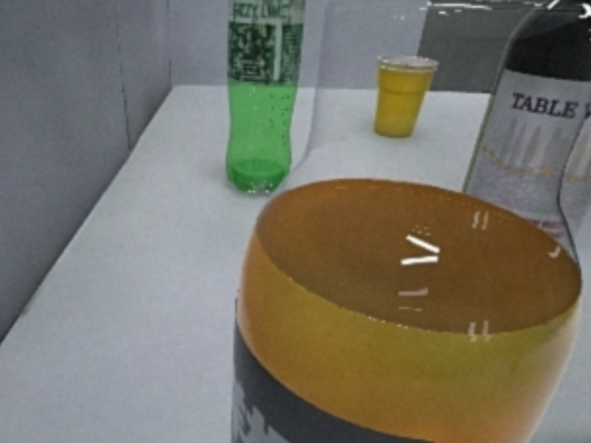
Q1. Assess if the orange juice bottle at pixel (395, 245) is at a larger distance from the camera than the green soda bottle at pixel (271, 32).
A1. no

Q2. What's the length of the vector from the orange juice bottle at pixel (395, 245) to the point at (142, 156)?
A2. Just about 480 mm.

Q3. Which is nearer to us in this shot, the point at (286, 344) or the point at (278, 70)?
A3. The point at (286, 344) is nearer the lens.

Q4. Give me the depth of the point at (189, 243).
A4. It's roughly 331 mm from the lens.

Q5. The point at (296, 358) is less than 100 mm from camera, true?
A5. yes

